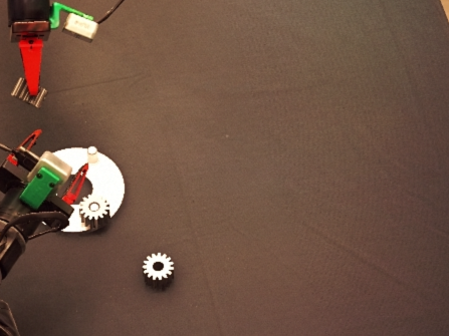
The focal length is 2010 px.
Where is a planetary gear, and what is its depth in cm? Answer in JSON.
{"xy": [104, 208], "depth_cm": 273.8}
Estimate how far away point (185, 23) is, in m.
2.95
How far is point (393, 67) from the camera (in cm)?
290.6
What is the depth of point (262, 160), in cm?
281.9
